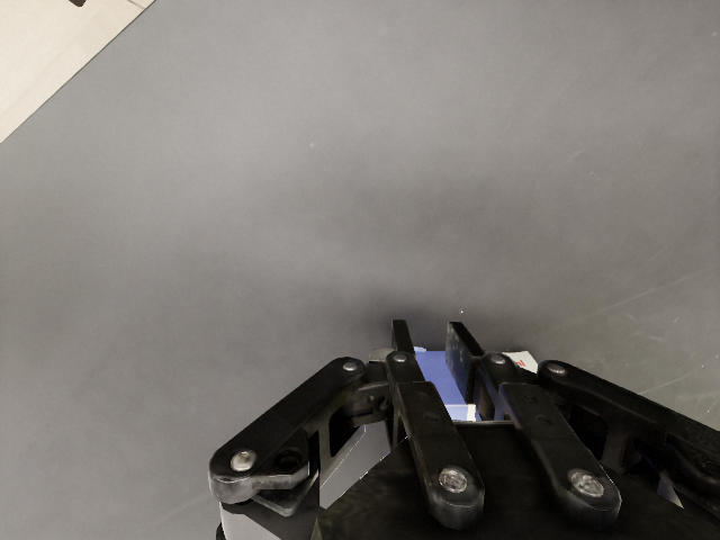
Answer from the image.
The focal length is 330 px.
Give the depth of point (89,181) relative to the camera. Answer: 17.9 centimeters
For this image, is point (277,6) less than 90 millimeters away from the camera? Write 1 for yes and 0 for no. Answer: 0
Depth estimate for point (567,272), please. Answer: 18.9 centimeters
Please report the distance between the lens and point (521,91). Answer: 16.1 centimeters
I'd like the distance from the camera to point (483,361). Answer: 12.2 centimeters
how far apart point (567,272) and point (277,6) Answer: 20.0 centimeters
